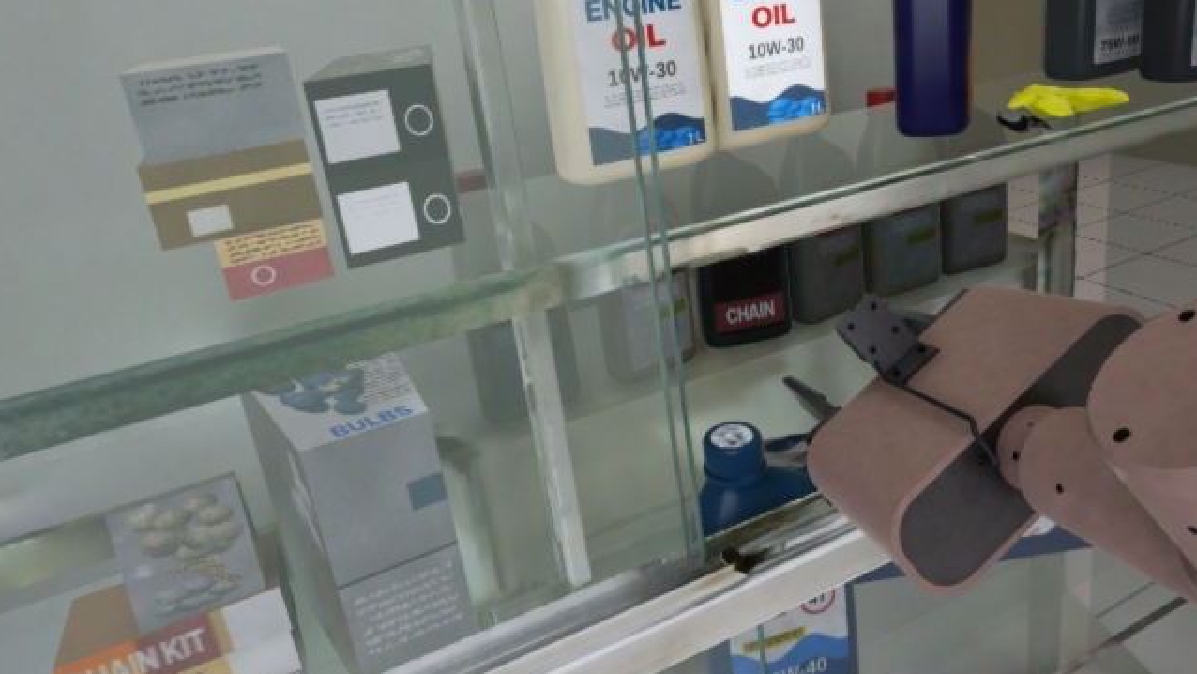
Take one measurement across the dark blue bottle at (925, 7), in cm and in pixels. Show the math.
Real size ≈ 6.0 cm
Edge pixels: (891, 8), (973, 6)
Size in pixels = √((973 − 891)² + (8 − 6)²) = 82 px
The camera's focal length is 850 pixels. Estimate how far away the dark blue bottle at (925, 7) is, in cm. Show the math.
Depth = focal length × real size / size in pixels = 850 × 6.0 / 82 = 62.2 cm
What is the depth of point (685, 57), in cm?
64.2
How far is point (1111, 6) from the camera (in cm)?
79.7
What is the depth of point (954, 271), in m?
1.16
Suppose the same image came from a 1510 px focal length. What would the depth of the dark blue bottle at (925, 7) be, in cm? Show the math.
Depth = focal length × real size / size in pixels = 1510 × 6.0 / 82 = 110.5 cm
